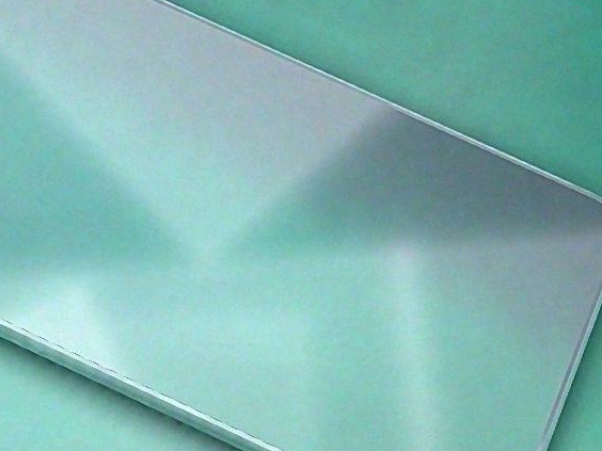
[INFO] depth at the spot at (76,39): 0.21 metres
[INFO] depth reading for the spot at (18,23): 0.21 metres
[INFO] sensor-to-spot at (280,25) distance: 0.23 metres
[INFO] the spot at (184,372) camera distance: 0.19 metres
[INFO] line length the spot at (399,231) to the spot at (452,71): 0.04 metres
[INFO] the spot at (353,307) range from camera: 0.20 metres
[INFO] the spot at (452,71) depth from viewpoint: 0.23 metres
